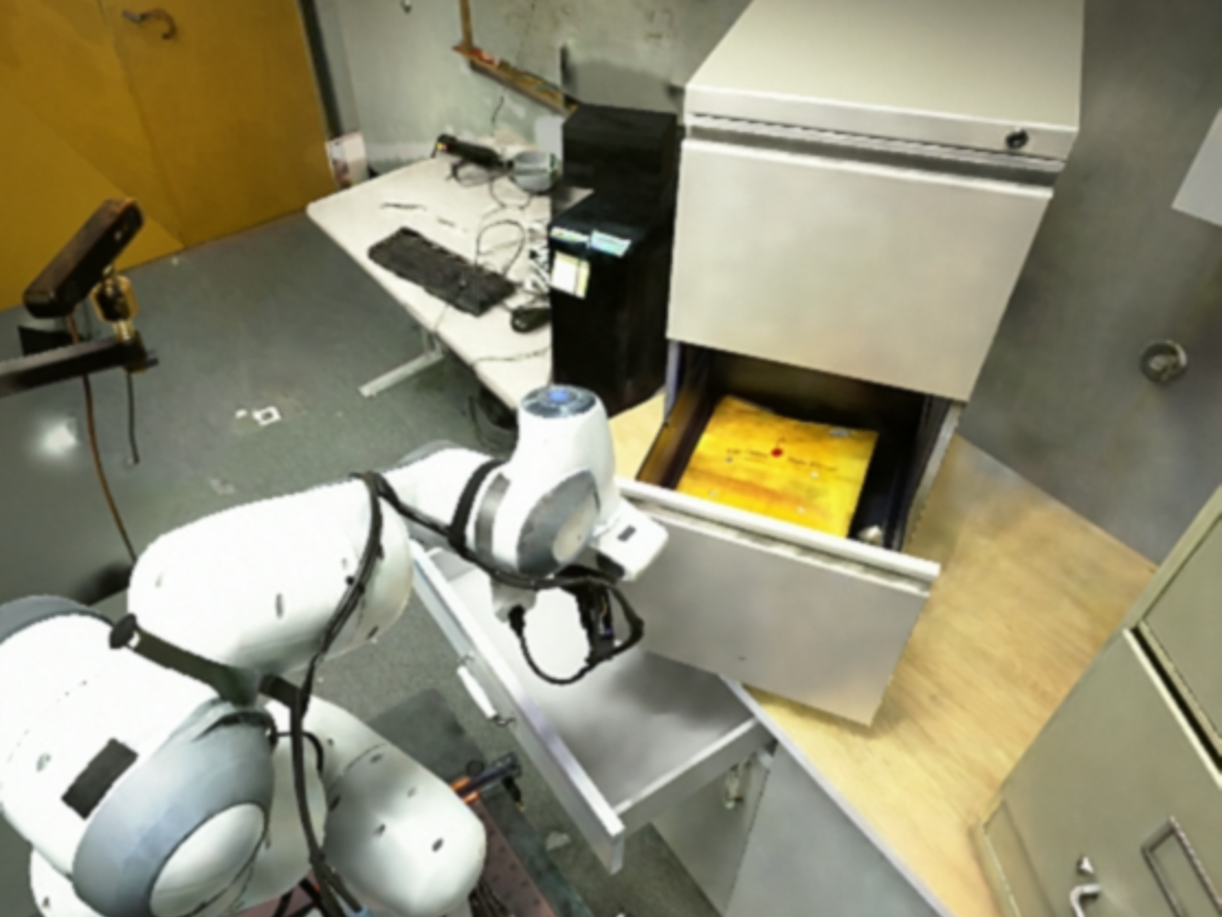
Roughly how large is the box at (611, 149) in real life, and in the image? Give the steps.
Real span ~ 21.1 cm
Edges: (562, 144), (674, 157)
Span in pixels = sqrt((674 - 562)**2 + (157 - 144)**2) = 113 px
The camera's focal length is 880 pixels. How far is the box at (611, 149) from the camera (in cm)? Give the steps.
Depth = focal length * real span / span in pixels = 880 * 21.1 / 113 = 164.3 cm
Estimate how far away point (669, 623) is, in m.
1.125
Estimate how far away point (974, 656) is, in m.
1.204
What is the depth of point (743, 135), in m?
0.967
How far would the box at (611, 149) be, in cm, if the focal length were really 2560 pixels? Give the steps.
Depth = focal length * real span / span in pixels = 2560 * 21.1 / 113 = 478.0 cm
